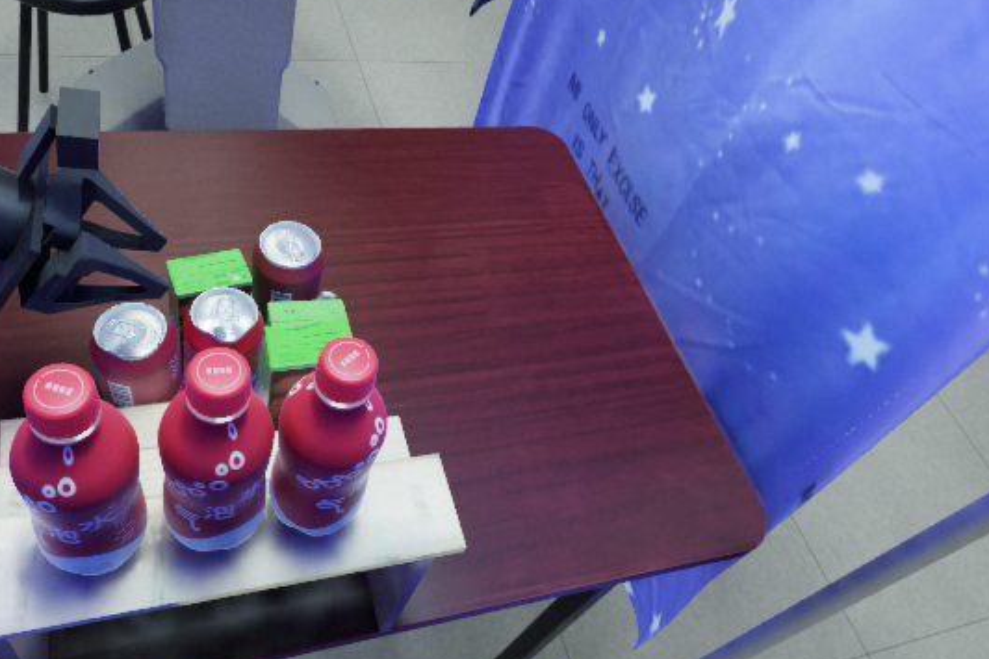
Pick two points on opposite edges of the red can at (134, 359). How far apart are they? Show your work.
Actual span ≈ 8.3 cm
Edge pixels: (126, 302), (142, 404)
Span in pixels = √((142 - 126)² + (404 - 302)²) = 103 px
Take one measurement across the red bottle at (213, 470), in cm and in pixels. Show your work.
Actual span ≈ 5.1 cm
Edge pixels: (163, 470), (267, 470)
Span in pixels = 267 - 163 = 104 px
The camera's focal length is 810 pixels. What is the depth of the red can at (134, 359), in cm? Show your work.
Distance = focal length × actual span / span in pixels = 810 × 8.3 / 103 = 65.3 cm
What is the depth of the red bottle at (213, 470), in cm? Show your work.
Distance = focal length × actual span / span in pixels = 810 × 5.1 / 104 = 39.7 cm
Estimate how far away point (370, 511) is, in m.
0.527
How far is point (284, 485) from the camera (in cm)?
46.6
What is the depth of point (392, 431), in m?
0.637
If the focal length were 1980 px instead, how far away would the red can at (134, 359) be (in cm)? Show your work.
Distance = focal length × actual span / span in pixels = 1980 × 8.3 / 103 = 159.6 cm
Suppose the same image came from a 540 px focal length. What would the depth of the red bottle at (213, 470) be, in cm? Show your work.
Distance = focal length × actual span / span in pixels = 540 × 5.1 / 104 = 26.5 cm
